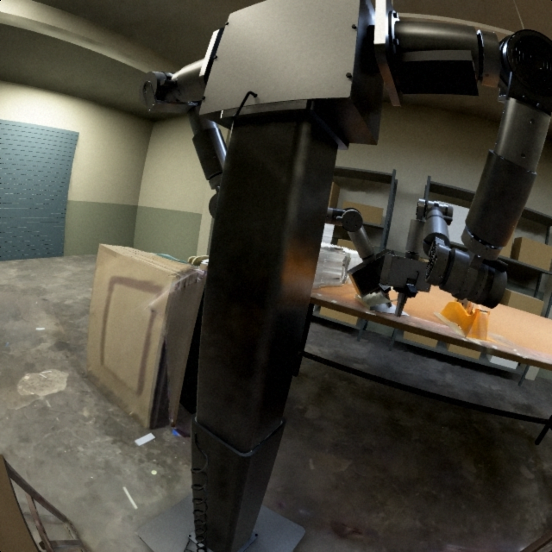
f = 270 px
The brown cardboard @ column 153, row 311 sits 118.1 cm from the camera.
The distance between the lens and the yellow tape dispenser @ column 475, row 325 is 60.3 cm.
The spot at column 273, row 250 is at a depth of 35.9 cm.
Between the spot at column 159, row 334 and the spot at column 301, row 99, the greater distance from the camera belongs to the spot at column 159, row 334.
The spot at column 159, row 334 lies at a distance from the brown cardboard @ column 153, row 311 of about 11.4 cm.
